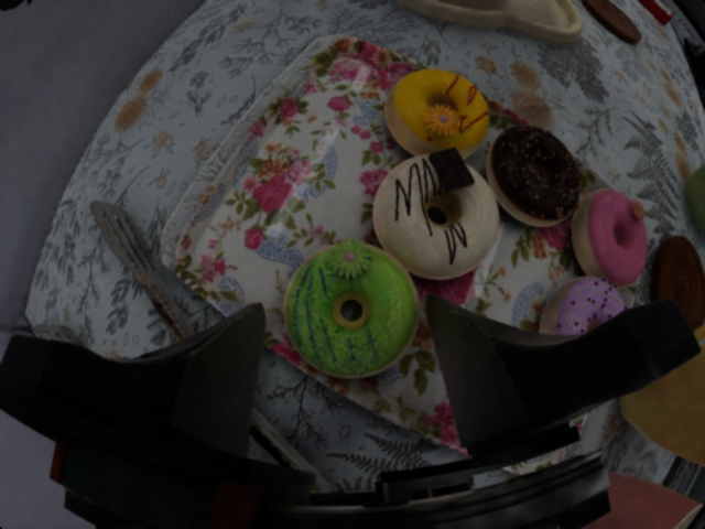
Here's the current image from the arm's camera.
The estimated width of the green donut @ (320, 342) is 6.7 cm.
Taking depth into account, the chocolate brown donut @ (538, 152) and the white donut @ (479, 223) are 7.2 cm apart.
